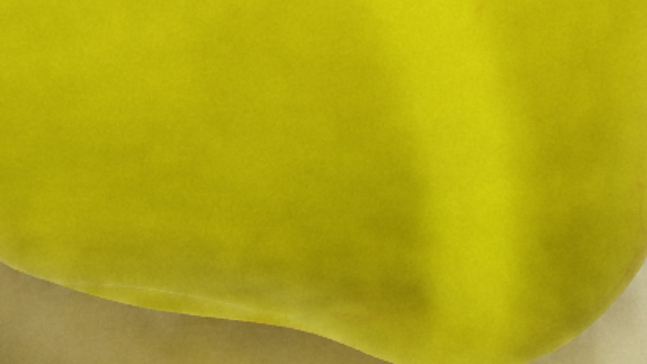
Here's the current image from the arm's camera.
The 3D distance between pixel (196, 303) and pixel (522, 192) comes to 3.7 centimetres.
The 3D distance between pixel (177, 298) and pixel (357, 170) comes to 3.4 centimetres.
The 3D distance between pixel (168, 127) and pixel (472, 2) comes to 2.1 centimetres.
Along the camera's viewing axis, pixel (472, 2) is 10.6 centimetres out.
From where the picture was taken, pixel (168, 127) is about 10.8 centimetres away.
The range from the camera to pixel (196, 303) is 13.7 centimetres.
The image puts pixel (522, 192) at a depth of 11.0 centimetres.
